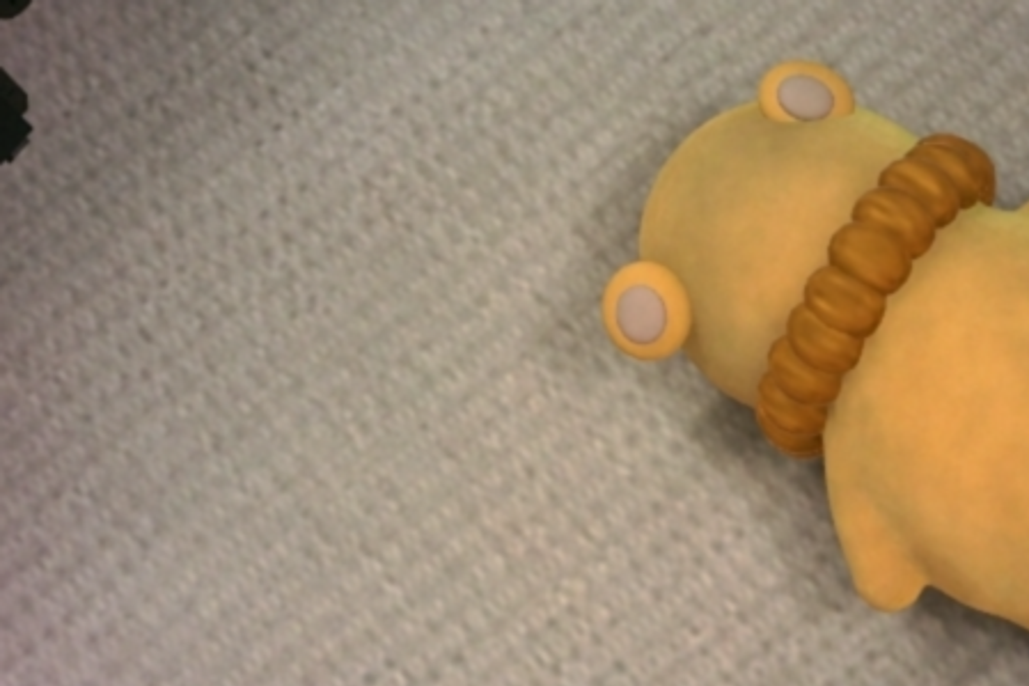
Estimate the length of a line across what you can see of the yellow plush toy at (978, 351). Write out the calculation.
True span ≈ 12.1 cm
Edges: (901, 607), (1022, 206)
Apparent span = √((1022 − 901)² + (607 − 206)²) = 419 px
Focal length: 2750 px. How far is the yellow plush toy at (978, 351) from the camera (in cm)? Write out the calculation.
Depth = focal length × true span ÷ apparent span = 2750 × 12.1 ÷ 419 = 79.4 cm
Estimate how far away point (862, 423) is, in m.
0.782
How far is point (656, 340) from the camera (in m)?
0.809
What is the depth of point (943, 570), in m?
0.788
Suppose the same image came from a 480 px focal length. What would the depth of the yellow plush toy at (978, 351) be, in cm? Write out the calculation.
Depth = focal length × true span ÷ apparent span = 480 × 12.1 ÷ 419 = 13.9 cm
